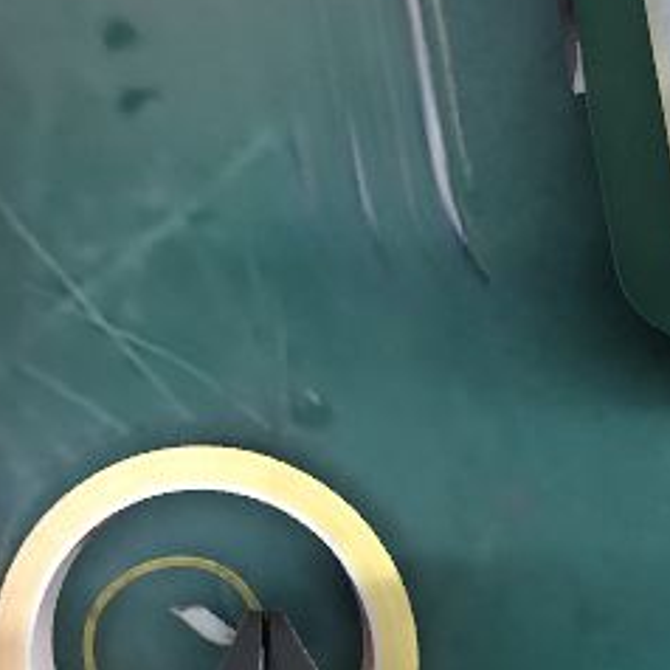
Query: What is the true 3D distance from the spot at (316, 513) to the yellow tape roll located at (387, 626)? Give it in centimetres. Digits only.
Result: 2.9
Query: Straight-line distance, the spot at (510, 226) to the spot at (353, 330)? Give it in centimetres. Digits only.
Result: 4.4
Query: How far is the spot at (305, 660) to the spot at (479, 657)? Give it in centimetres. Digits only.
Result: 5.6
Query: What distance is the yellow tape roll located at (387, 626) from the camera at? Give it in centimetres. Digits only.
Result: 8.9
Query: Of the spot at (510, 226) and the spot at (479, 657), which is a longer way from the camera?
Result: spot at (510, 226)
